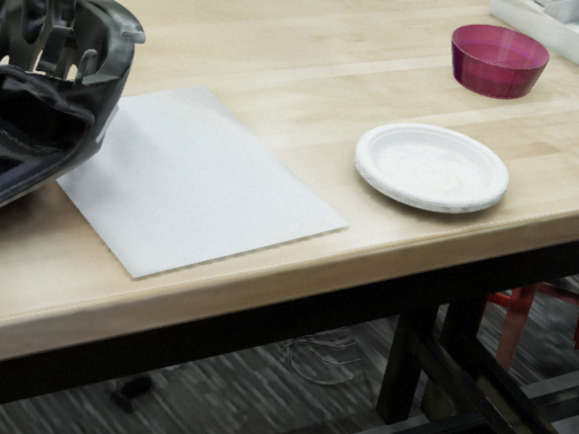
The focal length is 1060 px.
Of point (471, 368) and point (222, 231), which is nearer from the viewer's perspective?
point (222, 231)

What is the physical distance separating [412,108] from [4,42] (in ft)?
1.446

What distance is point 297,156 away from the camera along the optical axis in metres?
1.066

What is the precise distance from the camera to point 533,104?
1244 millimetres

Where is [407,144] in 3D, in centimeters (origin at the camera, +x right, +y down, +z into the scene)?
(12.2, -7.5, 109.7)

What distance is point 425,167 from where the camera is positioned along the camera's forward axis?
106.2 centimetres

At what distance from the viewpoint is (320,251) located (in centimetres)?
93.6

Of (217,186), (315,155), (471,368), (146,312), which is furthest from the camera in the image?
(471,368)

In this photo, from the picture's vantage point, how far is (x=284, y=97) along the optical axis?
116.7cm

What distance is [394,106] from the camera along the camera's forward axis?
1.188 m

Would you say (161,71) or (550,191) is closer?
(550,191)

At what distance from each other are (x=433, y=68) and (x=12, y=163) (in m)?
0.605

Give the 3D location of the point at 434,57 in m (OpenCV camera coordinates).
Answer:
(0.180, -0.198, 1.312)

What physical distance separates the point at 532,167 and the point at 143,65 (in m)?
0.439

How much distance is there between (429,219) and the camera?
1003mm

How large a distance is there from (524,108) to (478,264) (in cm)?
26.6

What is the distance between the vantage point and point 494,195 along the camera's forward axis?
39.76 inches
